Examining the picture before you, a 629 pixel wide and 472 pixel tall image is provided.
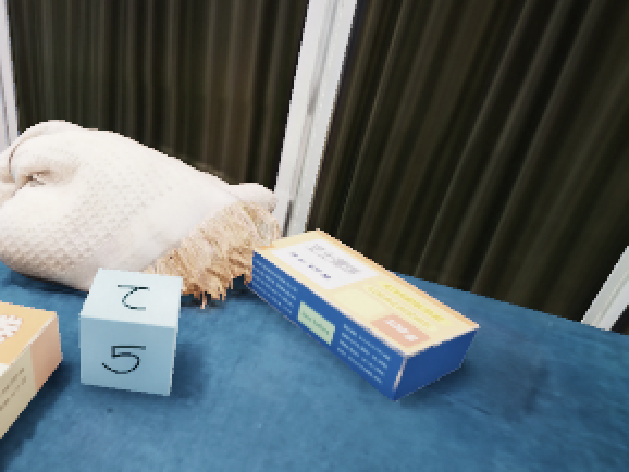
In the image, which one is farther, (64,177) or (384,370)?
(64,177)

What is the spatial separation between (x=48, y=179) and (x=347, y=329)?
1.079ft

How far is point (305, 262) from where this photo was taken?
1.740ft

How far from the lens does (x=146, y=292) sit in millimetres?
387

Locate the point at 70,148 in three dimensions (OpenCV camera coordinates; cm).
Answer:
(-24.9, -9.4, 51.2)

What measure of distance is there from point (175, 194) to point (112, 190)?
0.062 meters

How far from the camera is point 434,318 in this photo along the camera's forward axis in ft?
1.578

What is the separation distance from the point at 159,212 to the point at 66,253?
3.92 inches

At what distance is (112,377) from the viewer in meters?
0.371

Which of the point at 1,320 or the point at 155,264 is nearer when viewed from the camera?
the point at 1,320

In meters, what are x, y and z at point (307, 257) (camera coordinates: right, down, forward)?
(-0.009, 0.022, 0.540)

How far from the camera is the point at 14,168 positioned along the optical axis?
20.10 inches

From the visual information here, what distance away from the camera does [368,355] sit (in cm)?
45.0

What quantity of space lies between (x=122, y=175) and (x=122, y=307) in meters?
0.172

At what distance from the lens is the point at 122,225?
1.559ft

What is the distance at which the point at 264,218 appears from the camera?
559mm

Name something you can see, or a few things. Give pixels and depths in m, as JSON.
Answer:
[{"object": "beige fringed cloth", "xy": [144, 218], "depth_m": 0.481}, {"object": "light blue number cube", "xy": [116, 316], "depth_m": 0.352}]
